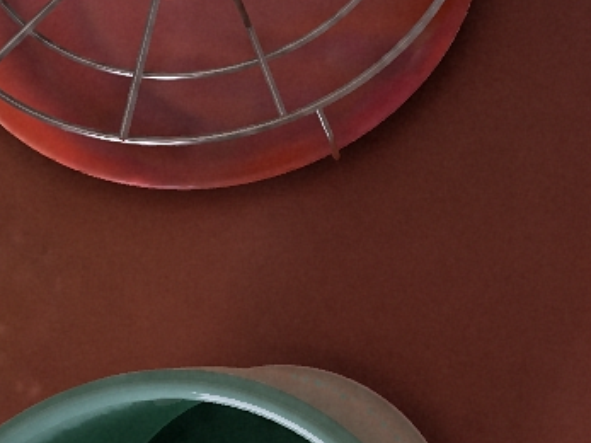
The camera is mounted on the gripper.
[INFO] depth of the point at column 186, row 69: 0.235 meters
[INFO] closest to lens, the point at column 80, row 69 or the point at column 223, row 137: the point at column 223, row 137
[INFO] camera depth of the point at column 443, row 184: 0.213 meters
